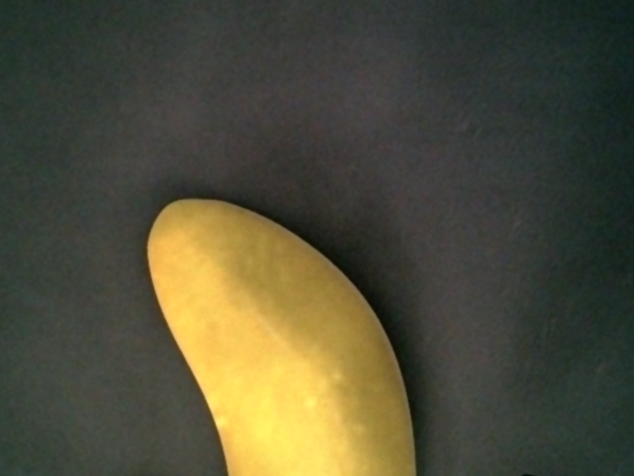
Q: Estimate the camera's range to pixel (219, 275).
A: Pixel (219, 275) sits about 12.8 cm away.
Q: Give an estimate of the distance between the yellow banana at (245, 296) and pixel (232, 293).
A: That's roughly 0.2 cm.
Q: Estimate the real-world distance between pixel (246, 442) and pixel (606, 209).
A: Approximately 6.8 cm.
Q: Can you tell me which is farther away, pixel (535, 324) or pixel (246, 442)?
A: That would be pixel (535, 324).
